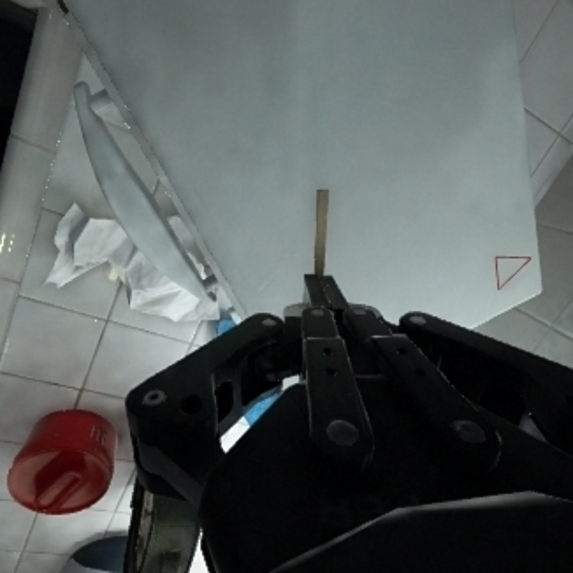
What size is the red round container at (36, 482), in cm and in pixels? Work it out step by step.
Actual size ≈ 11.6 cm
Opposite edges: (21, 447), (112, 477)
Size in pixels = √((112 - 21)² + (477 - 447)²) = 96 px
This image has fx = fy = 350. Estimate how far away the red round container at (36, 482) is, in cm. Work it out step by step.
Distance from the camera = focal length · actual size / size in pixels = 350 · 11.6 / 96 = 42.3 cm
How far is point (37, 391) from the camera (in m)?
0.450
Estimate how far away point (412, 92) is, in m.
0.199
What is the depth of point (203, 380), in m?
0.091
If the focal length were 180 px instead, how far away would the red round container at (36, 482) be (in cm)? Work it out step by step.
Distance from the camera = focal length · actual size / size in pixels = 180 · 11.6 / 96 = 21.8 cm
